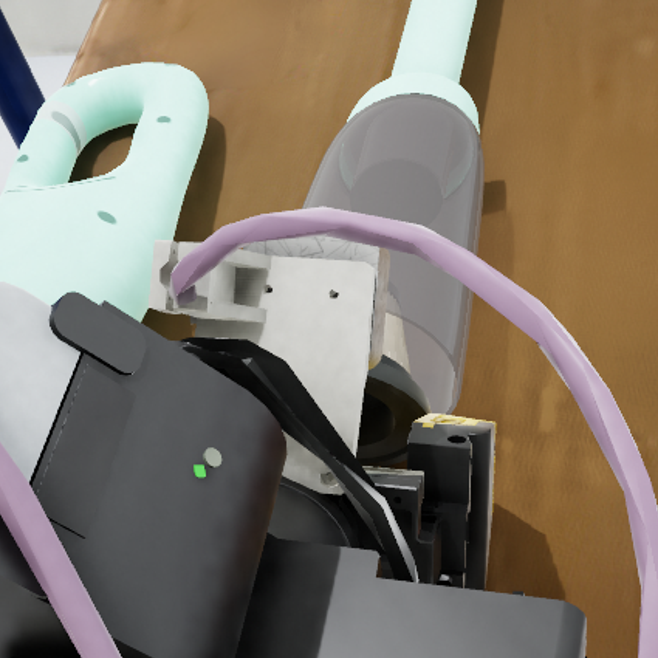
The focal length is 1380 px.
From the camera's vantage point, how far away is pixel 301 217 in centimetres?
33.4

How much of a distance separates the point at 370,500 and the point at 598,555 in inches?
7.66

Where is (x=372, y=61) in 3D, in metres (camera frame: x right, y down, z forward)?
(0.022, -0.138, 0.709)

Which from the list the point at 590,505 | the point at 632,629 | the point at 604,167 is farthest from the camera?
the point at 604,167

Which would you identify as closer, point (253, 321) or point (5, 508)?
point (5, 508)

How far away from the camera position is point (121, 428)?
27.4 cm

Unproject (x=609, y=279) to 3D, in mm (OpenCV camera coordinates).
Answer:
(120, -21, 588)

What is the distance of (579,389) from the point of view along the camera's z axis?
279mm

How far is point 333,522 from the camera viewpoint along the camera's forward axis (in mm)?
407

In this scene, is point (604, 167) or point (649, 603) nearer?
point (649, 603)

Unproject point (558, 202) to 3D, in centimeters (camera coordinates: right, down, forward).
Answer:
(10.4, -5.7, 62.2)

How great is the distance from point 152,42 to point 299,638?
0.50 m

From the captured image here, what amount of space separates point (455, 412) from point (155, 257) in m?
0.20

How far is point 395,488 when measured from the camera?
409 millimetres

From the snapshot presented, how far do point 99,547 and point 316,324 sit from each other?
0.498ft

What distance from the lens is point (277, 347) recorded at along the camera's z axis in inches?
15.87

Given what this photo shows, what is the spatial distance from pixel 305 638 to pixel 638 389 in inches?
10.66

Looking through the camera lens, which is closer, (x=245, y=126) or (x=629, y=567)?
(x=629, y=567)

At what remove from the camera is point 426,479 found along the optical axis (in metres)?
0.43

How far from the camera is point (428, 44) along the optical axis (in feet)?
2.08

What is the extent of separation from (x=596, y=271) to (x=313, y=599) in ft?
1.01

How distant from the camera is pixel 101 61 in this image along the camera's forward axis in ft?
2.44

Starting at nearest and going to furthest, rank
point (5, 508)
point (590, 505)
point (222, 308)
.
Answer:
1. point (5, 508)
2. point (222, 308)
3. point (590, 505)
